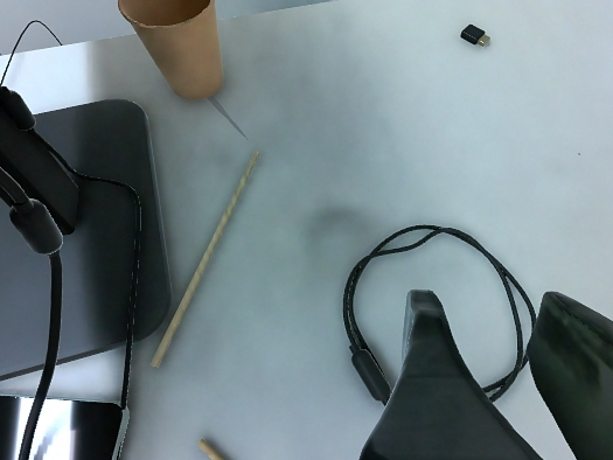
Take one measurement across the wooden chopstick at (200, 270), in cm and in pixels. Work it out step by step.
Physical size ~ 18.8 cm
Edge pixels: (153, 366), (259, 152)
Apparent size = sqrt((259 - 153)**2 + (366 - 152)**2) = 239 px
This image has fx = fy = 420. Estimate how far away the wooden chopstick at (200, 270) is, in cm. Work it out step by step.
Depth = focal length * physical size / apparent size = 420 * 18.8 / 239 = 33.0 cm
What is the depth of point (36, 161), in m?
0.279
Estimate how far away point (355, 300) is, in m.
0.311
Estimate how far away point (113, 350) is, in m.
0.295
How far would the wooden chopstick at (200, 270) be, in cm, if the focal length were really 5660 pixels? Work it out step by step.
Depth = focal length * physical size / apparent size = 5660 * 18.8 / 239 = 445.2 cm
